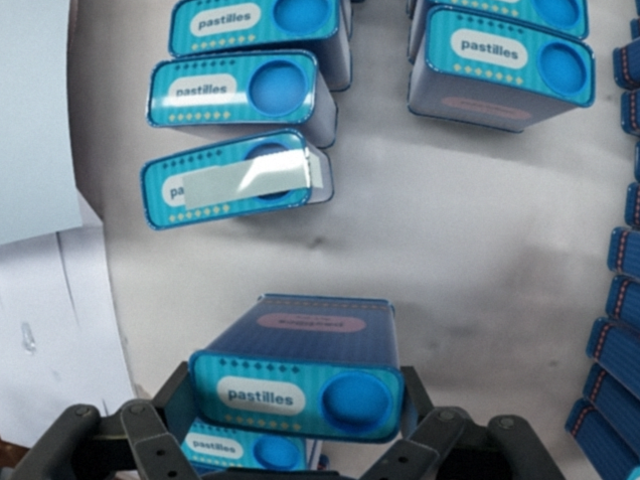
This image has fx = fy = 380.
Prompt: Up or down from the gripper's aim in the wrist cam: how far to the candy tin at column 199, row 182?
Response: 84 millimetres up.

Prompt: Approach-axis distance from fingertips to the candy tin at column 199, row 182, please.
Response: ~17 millimetres.

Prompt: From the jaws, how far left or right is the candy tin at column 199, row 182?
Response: 44 millimetres left.

